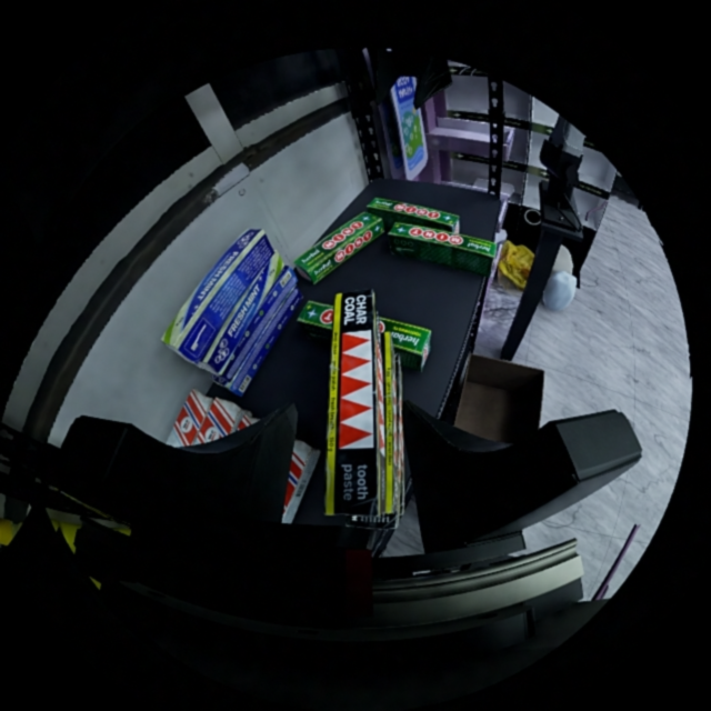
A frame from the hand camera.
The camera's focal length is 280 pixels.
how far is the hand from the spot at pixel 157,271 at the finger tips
13.1 inches
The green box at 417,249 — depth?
17.6 inches
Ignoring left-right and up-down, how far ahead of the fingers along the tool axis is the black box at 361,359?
2.5 inches
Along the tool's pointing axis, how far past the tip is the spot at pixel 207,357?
5.5 inches
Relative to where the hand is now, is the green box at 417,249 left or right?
right
